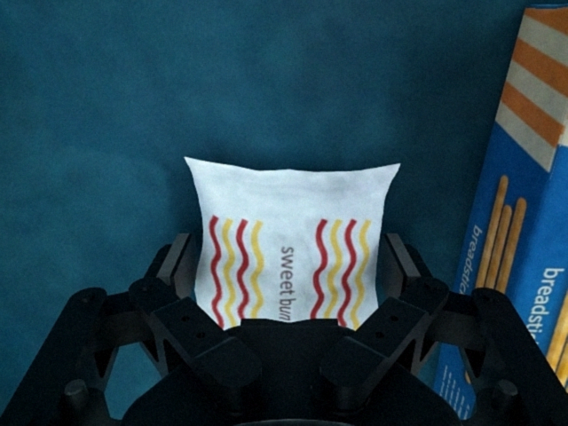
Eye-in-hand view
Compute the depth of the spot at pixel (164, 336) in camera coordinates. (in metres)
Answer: About 0.117 metres.
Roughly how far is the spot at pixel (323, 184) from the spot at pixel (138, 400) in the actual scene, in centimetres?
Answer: About 10.1 centimetres.
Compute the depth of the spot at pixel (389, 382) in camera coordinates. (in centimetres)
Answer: About 10.3 centimetres.
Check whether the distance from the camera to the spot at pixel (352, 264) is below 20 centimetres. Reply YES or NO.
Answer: YES.
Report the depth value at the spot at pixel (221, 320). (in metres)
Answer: About 0.179 metres.
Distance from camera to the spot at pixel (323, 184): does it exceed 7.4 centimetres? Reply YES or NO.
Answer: YES.
